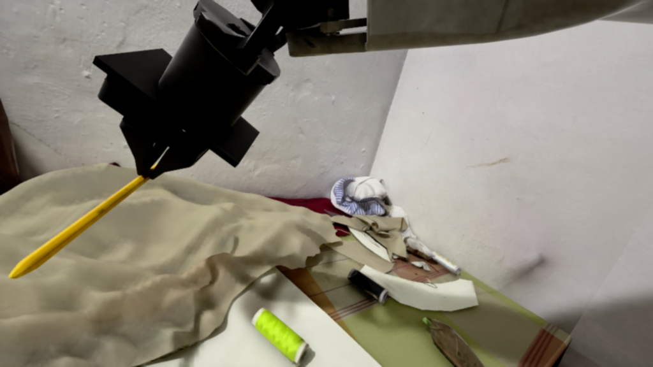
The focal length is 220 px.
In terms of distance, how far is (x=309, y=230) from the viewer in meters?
0.419

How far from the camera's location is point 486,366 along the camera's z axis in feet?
0.894

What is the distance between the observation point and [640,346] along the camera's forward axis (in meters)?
0.325

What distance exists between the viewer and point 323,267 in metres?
0.385

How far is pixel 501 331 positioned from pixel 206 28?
51.7cm

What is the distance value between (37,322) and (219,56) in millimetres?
245

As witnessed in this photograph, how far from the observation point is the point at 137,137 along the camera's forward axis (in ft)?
0.522

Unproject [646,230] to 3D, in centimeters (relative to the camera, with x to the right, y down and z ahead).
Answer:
(49.5, 7.3, 33.5)

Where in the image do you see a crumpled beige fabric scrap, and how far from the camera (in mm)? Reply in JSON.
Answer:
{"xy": [388, 226], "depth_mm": 583}

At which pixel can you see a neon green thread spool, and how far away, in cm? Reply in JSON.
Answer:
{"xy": [296, 350], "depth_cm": 20.9}

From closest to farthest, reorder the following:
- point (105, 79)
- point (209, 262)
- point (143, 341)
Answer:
1. point (105, 79)
2. point (143, 341)
3. point (209, 262)

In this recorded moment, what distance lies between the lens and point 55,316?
175mm

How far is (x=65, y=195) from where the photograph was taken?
1.057ft

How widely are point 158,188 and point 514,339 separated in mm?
653

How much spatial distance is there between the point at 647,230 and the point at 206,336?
63.1 cm

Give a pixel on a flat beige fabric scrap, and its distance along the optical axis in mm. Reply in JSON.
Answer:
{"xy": [381, 264], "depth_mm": 439}

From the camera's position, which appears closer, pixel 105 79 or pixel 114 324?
pixel 105 79

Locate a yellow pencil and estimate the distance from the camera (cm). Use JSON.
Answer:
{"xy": [88, 220], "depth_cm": 15.0}

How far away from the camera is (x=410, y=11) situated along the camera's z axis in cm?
10.4

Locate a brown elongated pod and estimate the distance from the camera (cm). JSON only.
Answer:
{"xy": [444, 332], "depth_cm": 27.4}

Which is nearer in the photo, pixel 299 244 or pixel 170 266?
pixel 170 266

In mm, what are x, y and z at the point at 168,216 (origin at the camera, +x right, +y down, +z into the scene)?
(-255, 54, 350)
